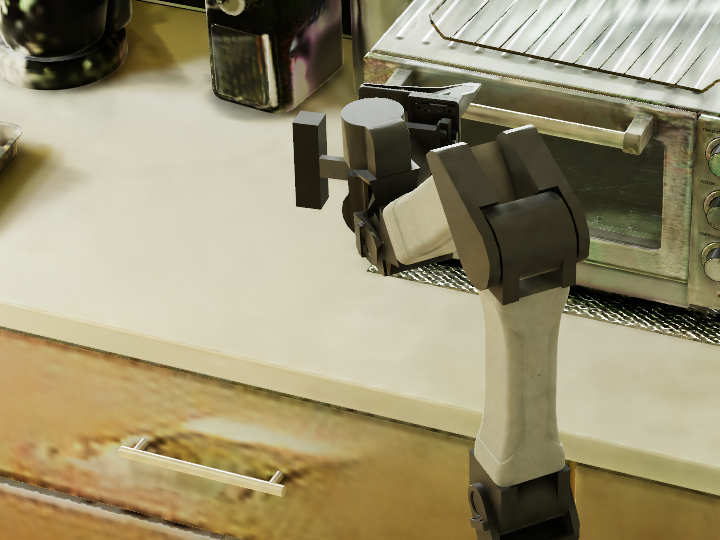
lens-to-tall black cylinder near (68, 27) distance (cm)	298
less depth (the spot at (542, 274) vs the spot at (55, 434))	spot at (542, 274)
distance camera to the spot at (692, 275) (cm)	252
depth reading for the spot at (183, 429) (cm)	265
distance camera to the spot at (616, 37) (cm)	255
